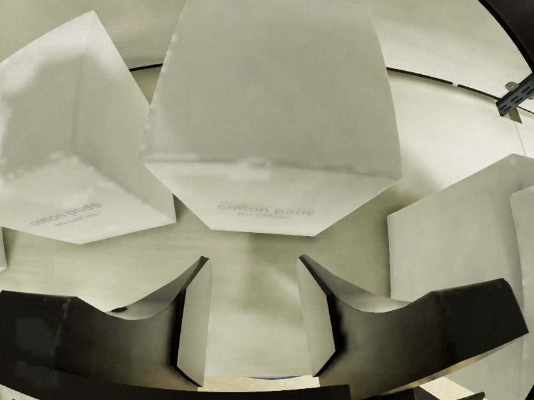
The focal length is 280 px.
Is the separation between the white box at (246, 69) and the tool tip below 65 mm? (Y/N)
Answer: N
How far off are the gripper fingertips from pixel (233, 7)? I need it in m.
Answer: 0.120 m, roughly.
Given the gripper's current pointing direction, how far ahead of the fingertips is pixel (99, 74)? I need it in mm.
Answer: I'd say 43 mm.
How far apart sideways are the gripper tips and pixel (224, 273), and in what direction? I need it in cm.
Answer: About 2.2 cm left.
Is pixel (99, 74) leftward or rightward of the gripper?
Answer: Left, judging by the image.
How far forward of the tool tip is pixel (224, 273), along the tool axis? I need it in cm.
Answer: 3.0 cm or so.
